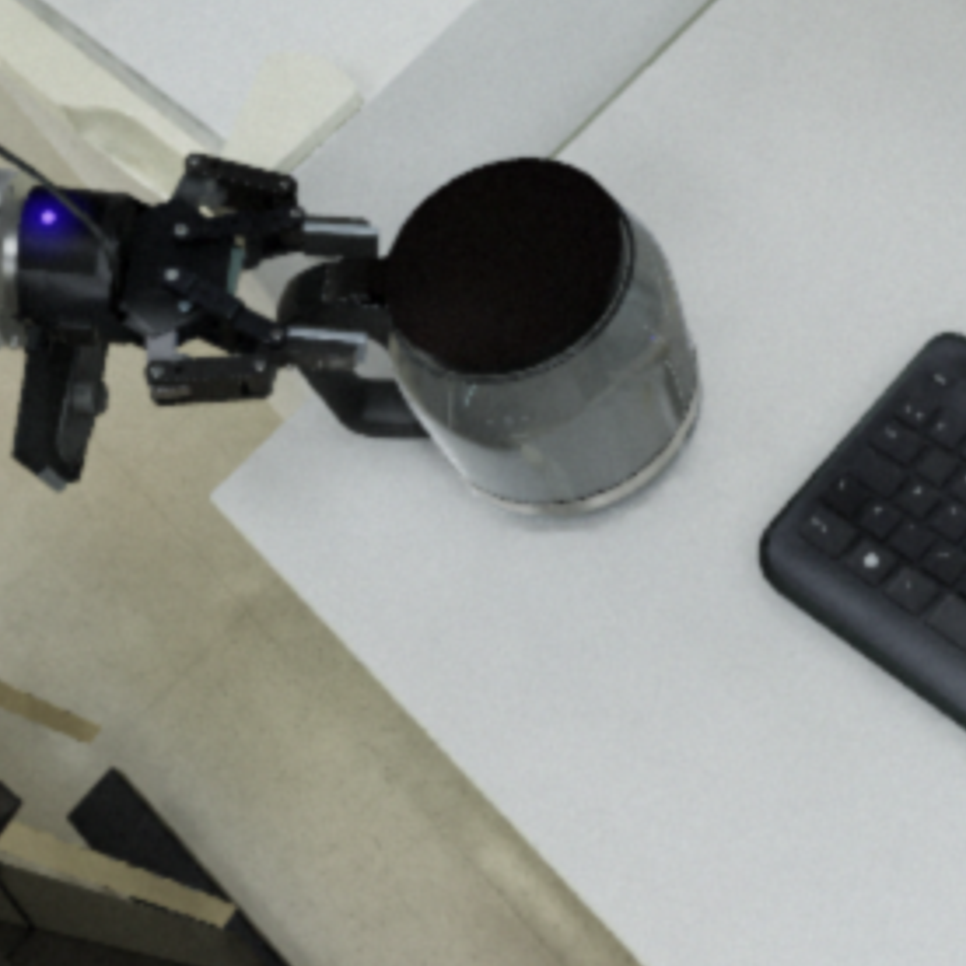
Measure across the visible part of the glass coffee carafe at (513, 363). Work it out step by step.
Physical size ~ 18.7 cm
Edge pixels: (417, 206), (606, 514)
Apparent size = sqrt((606 - 417)**2 + (514 - 206)**2) = 361 px
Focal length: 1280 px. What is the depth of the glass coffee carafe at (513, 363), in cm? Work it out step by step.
Depth = focal length * physical size / apparent size = 1280 * 18.7 / 361 = 66.3 cm
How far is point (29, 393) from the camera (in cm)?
67.1
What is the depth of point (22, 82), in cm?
86.3
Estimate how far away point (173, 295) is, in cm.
62.1
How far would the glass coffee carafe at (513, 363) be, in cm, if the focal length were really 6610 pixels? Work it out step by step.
Depth = focal length * physical size / apparent size = 6610 * 18.7 / 361 = 342.4 cm
